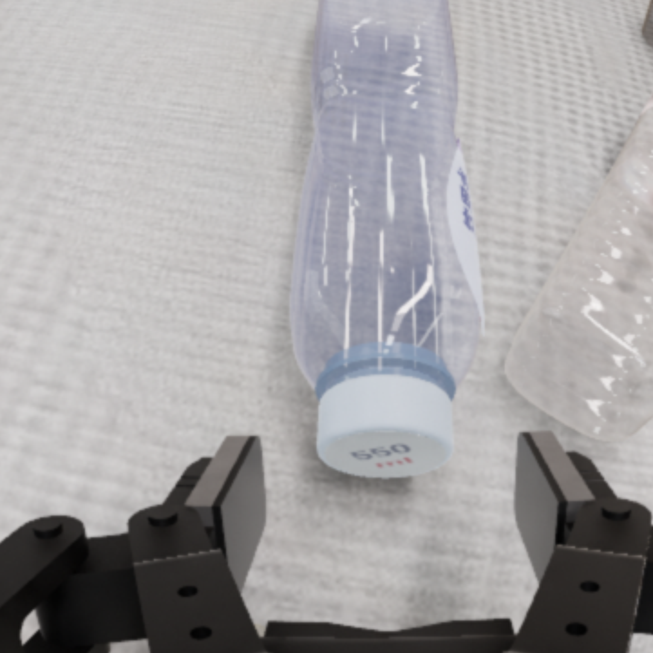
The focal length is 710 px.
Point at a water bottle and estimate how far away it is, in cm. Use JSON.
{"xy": [371, 145], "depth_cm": 20.6}
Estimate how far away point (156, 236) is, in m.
0.25
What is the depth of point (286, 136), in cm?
28.2
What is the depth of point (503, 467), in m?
0.22
